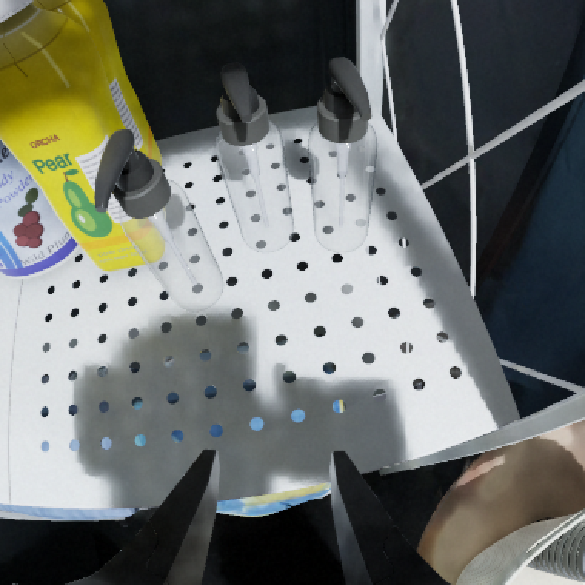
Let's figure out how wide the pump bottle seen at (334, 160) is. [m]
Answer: 0.037 m
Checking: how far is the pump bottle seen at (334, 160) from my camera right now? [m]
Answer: 0.213 m
